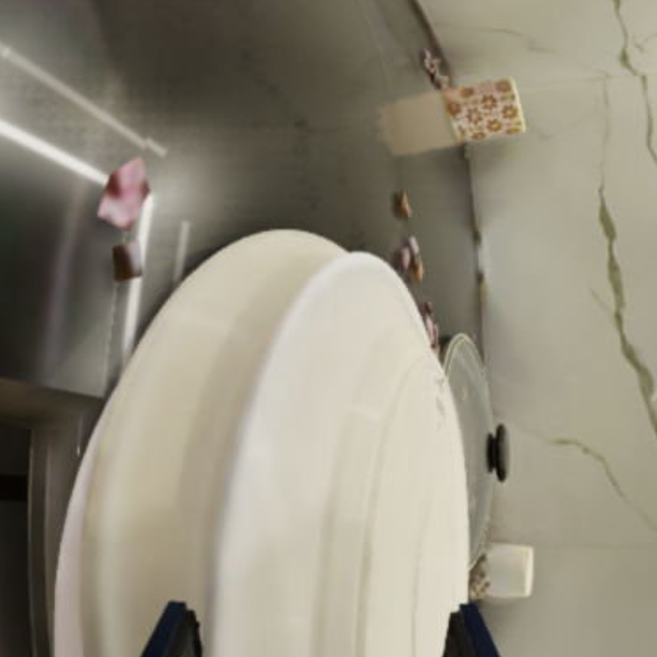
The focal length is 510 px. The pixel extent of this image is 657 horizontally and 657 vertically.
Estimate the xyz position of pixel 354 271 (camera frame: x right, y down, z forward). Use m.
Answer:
(0.009, -0.021, 0.181)

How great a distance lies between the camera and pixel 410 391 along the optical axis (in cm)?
18.5

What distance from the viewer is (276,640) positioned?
0.094m

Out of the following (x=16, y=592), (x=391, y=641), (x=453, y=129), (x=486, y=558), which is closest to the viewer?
(x=391, y=641)

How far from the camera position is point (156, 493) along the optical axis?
116 mm

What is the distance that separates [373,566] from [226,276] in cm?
10.1

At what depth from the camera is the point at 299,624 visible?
10.1 cm

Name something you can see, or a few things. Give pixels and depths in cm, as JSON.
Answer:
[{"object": "small white cup", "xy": [504, 574], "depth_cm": 46.5}, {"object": "white plate", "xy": [341, 495], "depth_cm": 12.4}, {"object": "tall flower-patterned mug", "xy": [498, 98], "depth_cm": 58.7}]

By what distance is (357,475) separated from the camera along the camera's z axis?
0.427 feet

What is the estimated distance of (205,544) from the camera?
0.396ft

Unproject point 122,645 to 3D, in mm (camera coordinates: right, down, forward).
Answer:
(-49, 72, 95)

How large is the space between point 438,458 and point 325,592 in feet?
0.422

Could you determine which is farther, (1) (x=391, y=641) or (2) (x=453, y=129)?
(2) (x=453, y=129)

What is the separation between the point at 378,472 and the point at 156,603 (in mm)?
70

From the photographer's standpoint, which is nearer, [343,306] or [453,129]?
[343,306]

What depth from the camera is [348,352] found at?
0.154 metres

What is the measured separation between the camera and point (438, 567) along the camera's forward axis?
0.690ft

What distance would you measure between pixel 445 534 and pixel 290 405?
0.505 feet
